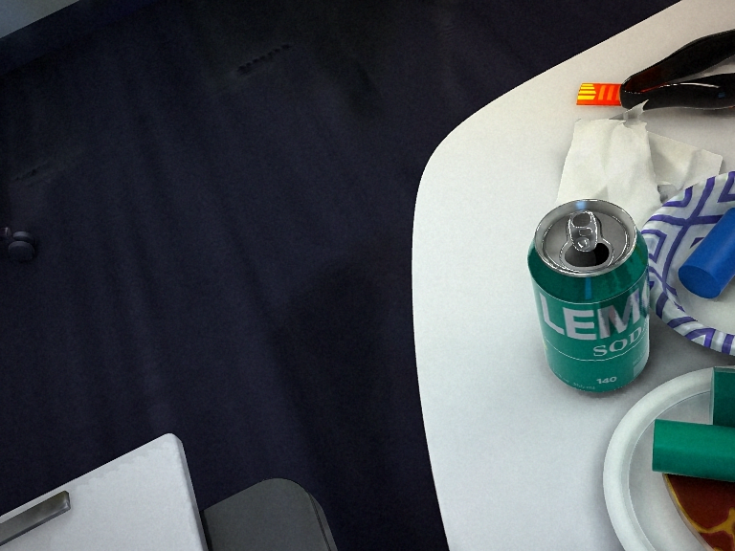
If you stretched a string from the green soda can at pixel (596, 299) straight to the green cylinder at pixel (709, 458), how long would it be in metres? 0.104 meters
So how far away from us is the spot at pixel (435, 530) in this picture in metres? 1.250 meters
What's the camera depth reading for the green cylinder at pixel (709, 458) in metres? 0.419 meters
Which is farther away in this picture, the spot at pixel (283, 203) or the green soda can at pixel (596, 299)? the spot at pixel (283, 203)
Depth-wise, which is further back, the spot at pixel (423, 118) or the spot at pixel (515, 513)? the spot at pixel (423, 118)
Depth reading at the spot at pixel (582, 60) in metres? 0.700 meters
